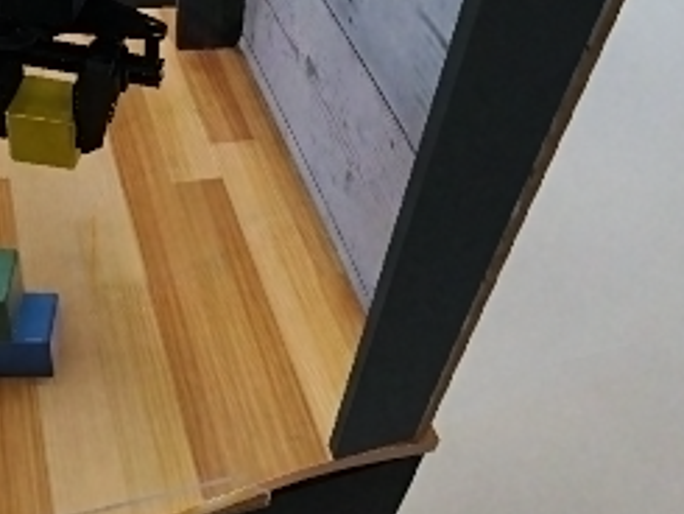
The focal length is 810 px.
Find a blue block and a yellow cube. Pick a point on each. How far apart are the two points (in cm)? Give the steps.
Blue block: pixel (9, 356), depth ≈ 37.0 cm
Yellow cube: pixel (40, 121), depth ≈ 35.7 cm
Difference in the image plane ≈ 10.8 cm
Depth difference = 37.0 - 35.7 = 1.3 cm
Distance = sqrt(difference in the image plane^2 + depth difference^2) = sqrt(10.8^2 + 1.3^2) = 10.9 cm
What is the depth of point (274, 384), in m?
0.41
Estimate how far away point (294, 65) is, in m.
0.51
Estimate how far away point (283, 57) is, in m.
0.52
